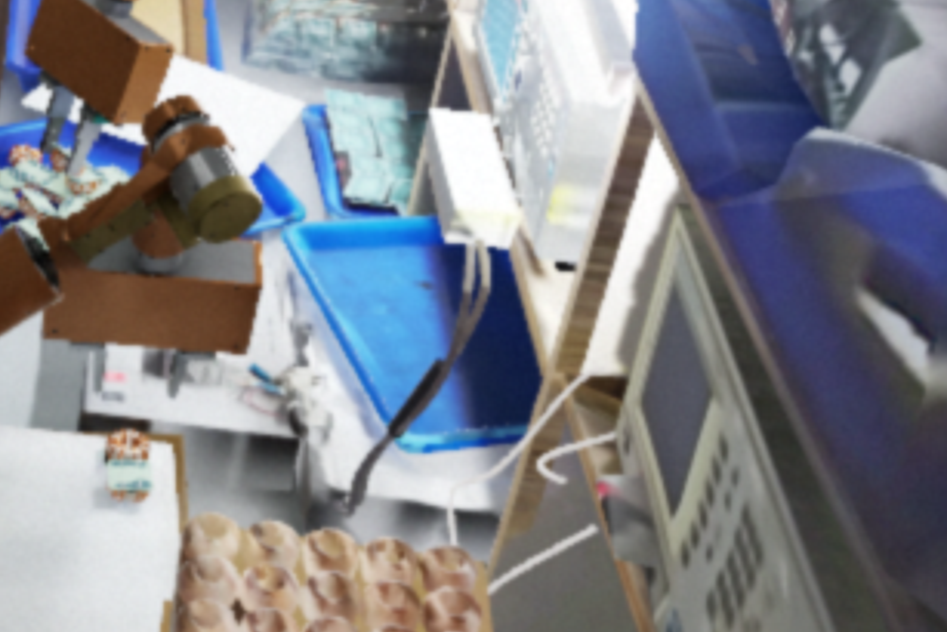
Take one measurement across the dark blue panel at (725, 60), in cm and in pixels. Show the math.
Physical span ≈ 9.4 cm
Opposite edges: (647, 98), (776, 37)
Apparent span = √((776 − 647)² + (98 − 37)²) = 143 px
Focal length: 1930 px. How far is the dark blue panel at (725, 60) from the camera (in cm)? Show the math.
Distance from the camera = focal length × physical span / apparent span = 1930 × 9.4 / 143 = 126.9 cm
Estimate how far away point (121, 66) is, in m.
1.790
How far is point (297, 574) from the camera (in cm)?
108.9
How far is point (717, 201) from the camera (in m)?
1.107
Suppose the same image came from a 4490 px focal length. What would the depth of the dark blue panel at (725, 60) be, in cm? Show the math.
Distance from the camera = focal length × physical span / apparent span = 4490 × 9.4 / 143 = 295.1 cm
